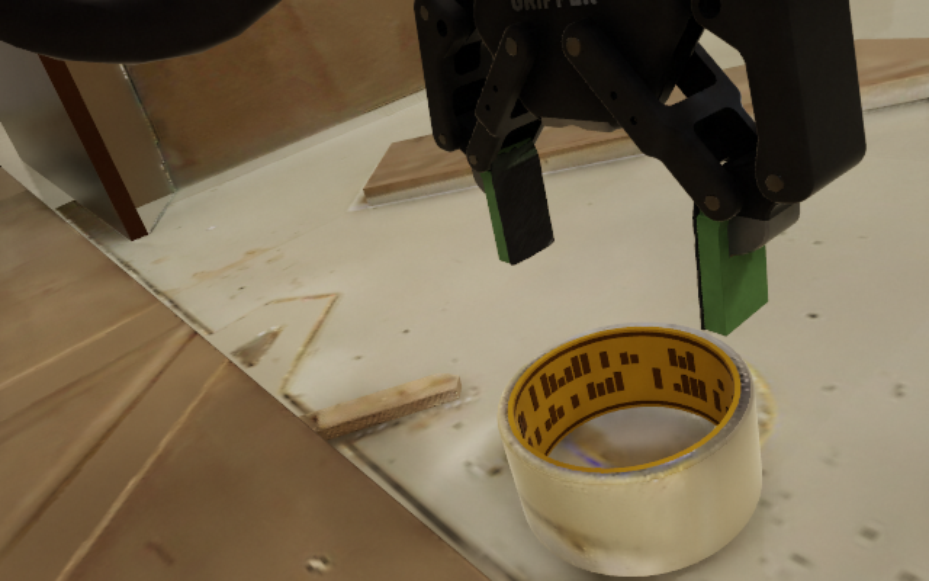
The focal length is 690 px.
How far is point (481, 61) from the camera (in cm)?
26.4
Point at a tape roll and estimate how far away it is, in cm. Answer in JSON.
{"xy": [671, 369], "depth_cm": 27.5}
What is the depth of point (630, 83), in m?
0.182
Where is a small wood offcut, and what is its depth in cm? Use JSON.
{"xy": [333, 423], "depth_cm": 32.7}
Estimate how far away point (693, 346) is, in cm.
26.0
